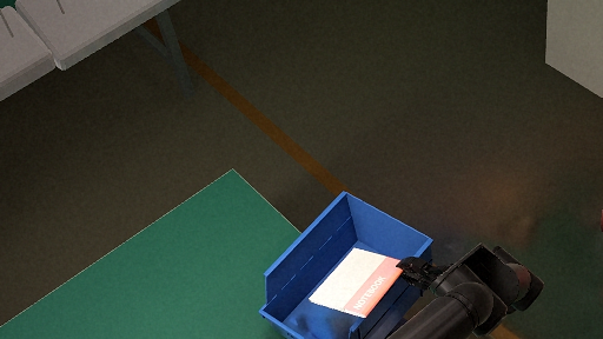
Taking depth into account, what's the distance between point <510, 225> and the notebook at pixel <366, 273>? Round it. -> 5 feet
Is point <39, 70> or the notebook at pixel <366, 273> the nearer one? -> point <39, 70>
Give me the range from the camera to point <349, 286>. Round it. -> 7 feet
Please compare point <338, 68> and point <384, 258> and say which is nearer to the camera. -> point <384, 258>
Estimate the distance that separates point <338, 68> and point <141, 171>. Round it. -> 3 feet
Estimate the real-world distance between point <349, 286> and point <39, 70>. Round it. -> 3 feet
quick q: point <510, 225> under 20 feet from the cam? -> yes
